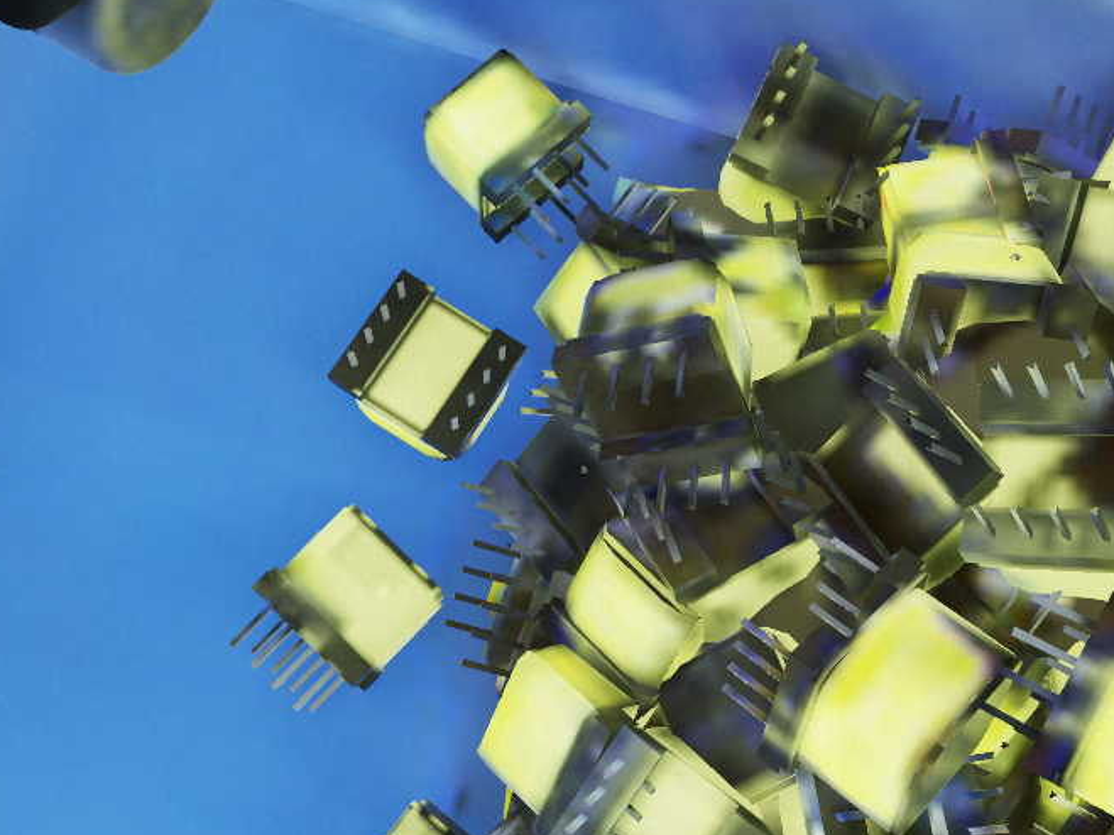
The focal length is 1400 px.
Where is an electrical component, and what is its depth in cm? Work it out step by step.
Location: (695, 364)
Endpoints: (632, 270), (679, 481)
Apparent size = √((679 - 632)² + (481 - 270)²) = 216 px
True size ≈ 2.4 cm
Distance from the camera = focal length × true size / apparent size = 1400 × 2.4 / 216 = 15.6 cm
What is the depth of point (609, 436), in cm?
15.4
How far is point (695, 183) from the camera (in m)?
0.205
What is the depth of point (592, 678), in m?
0.156
